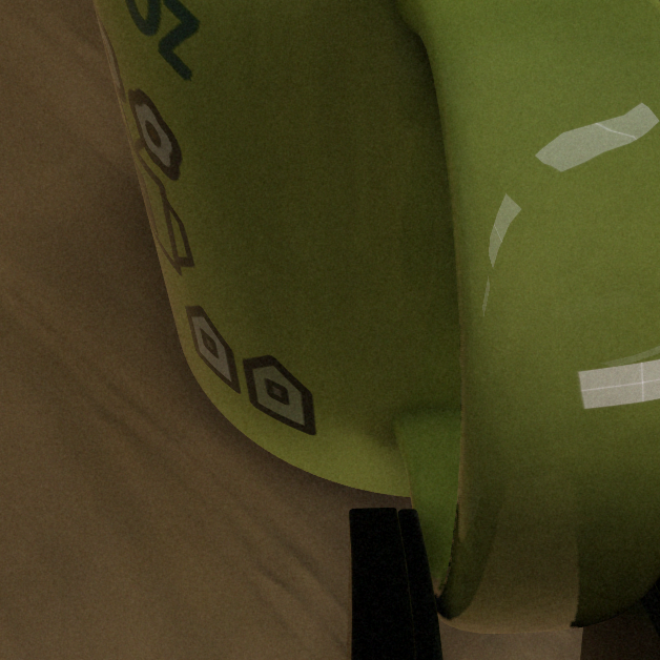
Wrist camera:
> Is the spot at pixel (435,64) farther from the camera than the spot at pixel (314,401), or is it the other way around? Answer in JSON.
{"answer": "spot at pixel (314,401)"}
> 4.8 in — is the spot at pixel (415,89) closer than that to the camera? Answer in JSON.
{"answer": true}
> Is the spot at pixel (151,158) located more distant from the camera compared to the spot at pixel (150,487)? Answer in JSON.
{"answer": false}
> What distance separates the spot at pixel (476,473) from the camera, in inches? Answer in JSON.
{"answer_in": 2.5}
> I'd like the distance from the camera to the spot at pixel (390,514). Report lengths in inches. Answer in JSON.
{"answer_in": 3.8}
> distance from the spot at pixel (435,64) to the spot at pixel (151,158), in inches? Answer in JSON.
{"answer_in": 2.1}
